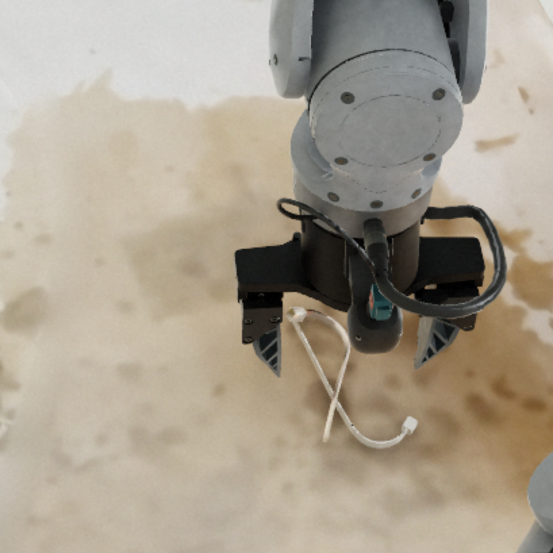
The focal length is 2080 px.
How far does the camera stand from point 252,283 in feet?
3.844

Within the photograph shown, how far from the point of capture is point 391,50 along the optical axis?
3.347 ft

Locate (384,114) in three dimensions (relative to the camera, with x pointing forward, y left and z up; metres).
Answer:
(1.026, -0.053, 0.080)

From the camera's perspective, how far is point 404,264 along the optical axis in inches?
45.44

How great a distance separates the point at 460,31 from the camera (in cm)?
106.4

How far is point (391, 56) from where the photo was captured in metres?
1.017

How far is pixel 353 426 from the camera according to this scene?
4.177 feet

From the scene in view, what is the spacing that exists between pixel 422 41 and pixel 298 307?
325 mm

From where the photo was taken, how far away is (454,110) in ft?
3.390

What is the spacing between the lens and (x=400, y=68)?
1.013 m

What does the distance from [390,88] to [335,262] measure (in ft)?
0.508

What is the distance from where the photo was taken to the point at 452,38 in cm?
107.4

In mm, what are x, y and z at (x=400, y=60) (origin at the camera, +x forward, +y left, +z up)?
(1016, -61, 106)

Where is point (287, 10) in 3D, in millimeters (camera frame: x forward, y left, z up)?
(1039, -5, 133)

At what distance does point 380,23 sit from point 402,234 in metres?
0.143
